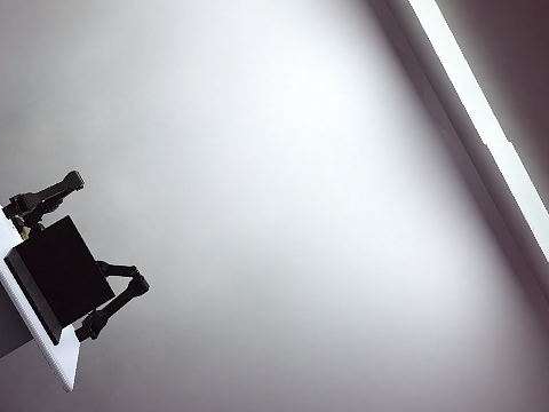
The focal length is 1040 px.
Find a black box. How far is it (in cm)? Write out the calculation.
Pixel: (47, 282)
Edges: (34, 234), (82, 316)
Apparent size = √((82 - 34)² + (316 - 234)²) = 95 px
Actual size ≈ 38.0 cm
Depth = focal length · actual size / apparent size = 1040 · 38.0 / 95 = 416.0 cm
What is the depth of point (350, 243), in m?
5.436
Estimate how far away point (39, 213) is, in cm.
476.7
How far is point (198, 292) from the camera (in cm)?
541.8
